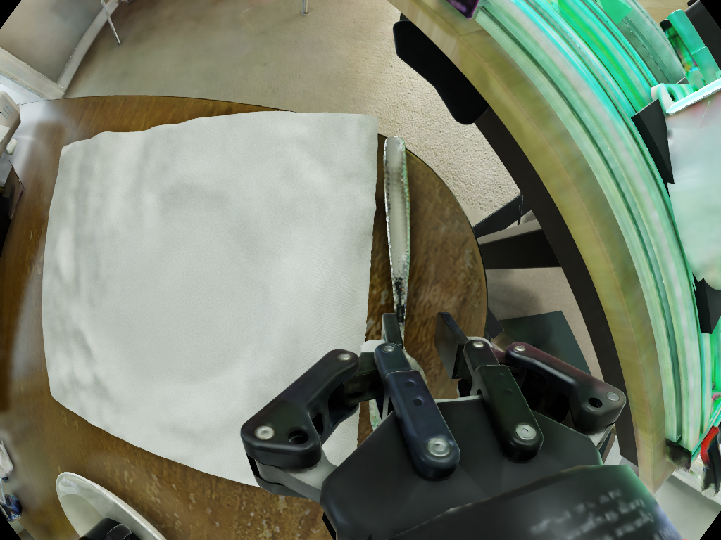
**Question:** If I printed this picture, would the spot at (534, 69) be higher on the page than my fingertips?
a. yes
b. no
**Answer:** a

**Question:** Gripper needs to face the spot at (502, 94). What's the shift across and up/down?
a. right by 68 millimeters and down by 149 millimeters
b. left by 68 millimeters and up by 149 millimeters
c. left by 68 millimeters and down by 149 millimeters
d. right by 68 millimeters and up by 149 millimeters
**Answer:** d

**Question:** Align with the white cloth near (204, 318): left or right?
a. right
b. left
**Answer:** b

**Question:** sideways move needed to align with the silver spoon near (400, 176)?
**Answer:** left by 3 millimeters

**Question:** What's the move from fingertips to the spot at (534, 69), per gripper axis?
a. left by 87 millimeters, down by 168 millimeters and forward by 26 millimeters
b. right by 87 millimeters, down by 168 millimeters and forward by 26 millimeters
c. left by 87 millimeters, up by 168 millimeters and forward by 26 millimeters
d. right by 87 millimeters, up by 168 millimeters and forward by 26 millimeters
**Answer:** d

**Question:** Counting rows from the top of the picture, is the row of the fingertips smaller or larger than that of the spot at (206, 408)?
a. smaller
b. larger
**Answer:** a

